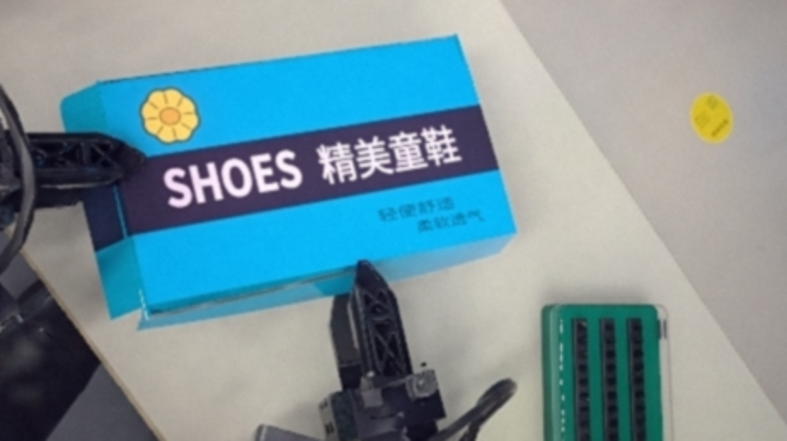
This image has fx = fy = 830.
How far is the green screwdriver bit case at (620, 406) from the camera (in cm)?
65.6
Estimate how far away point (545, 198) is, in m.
0.665
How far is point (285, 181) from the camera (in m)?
0.496
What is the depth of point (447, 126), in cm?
53.3
